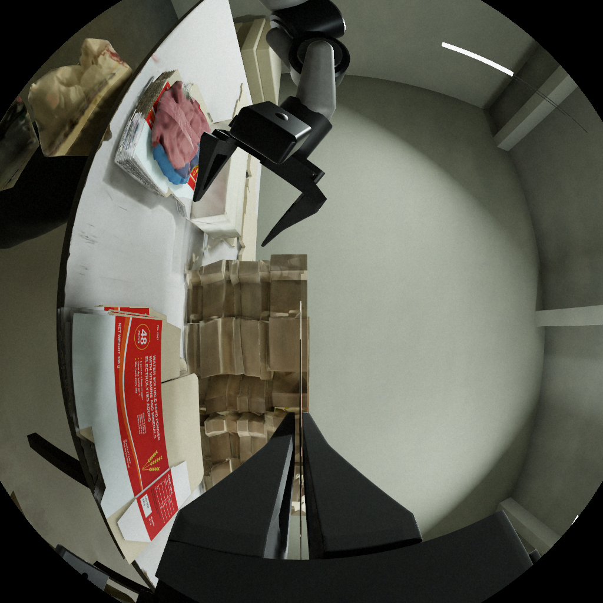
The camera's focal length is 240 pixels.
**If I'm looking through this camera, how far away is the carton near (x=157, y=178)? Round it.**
27 centimetres

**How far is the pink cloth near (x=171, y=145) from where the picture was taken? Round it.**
26 centimetres

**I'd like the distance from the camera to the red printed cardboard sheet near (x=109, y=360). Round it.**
19 centimetres

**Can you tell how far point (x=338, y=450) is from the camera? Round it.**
149 centimetres

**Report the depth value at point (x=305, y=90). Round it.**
16 centimetres

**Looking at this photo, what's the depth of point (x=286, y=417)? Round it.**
9 centimetres

